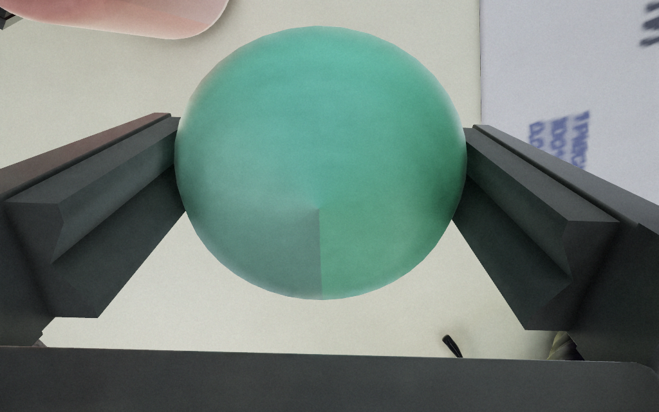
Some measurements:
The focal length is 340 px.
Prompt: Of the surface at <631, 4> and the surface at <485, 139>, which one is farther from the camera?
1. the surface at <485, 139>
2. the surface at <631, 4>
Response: 2

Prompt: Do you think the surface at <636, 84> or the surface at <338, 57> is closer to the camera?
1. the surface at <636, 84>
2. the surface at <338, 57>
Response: 2

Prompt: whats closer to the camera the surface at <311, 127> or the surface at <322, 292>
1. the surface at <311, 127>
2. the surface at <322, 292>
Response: 1

